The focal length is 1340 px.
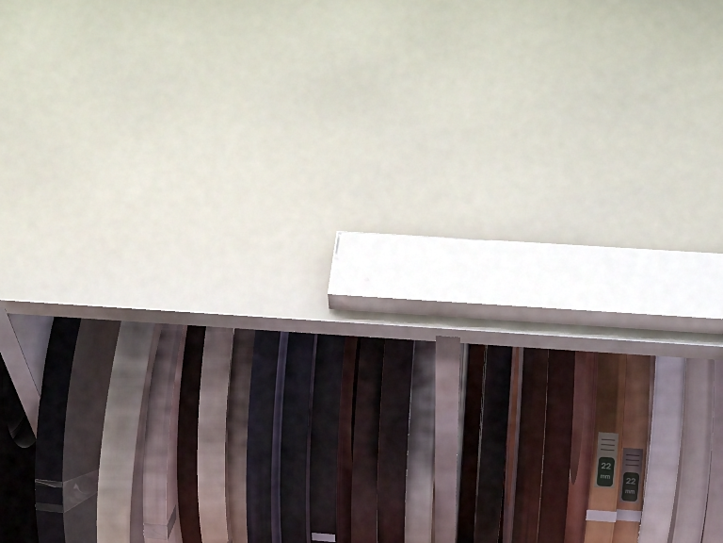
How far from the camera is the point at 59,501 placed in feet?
3.589

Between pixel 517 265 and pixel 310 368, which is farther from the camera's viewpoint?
pixel 310 368

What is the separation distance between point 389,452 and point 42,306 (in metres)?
0.314

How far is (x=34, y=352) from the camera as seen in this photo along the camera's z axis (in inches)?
41.86

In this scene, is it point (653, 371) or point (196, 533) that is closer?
point (653, 371)

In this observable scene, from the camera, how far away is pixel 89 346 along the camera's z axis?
1133 millimetres

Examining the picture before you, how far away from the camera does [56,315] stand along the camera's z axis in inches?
38.95

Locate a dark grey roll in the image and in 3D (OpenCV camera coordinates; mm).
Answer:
[306,350], at (-45, 65, 1103)

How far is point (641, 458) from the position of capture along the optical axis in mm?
1092

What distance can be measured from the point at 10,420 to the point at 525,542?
1.813 feet

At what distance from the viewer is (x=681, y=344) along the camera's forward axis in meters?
0.938

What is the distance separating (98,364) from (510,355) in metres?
0.354

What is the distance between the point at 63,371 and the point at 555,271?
0.411 m

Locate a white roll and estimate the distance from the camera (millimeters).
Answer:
(658, 472), 1078 millimeters

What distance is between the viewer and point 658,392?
3.504 ft

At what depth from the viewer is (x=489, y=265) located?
37.87 inches

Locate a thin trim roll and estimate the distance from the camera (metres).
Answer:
(216,385), 1.108 metres

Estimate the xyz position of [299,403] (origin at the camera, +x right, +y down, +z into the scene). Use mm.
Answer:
(-50, 108, 1098)

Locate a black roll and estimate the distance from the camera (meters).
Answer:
(490,429), 1.135 meters

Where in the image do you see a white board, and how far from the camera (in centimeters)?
(408, 286), 95.3 centimeters

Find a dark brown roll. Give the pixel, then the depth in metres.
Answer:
(388, 450), 1.115 metres

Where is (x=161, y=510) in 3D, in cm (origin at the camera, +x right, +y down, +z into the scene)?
(-16.6, 19.8, 111.6)

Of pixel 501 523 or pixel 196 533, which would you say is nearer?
pixel 196 533
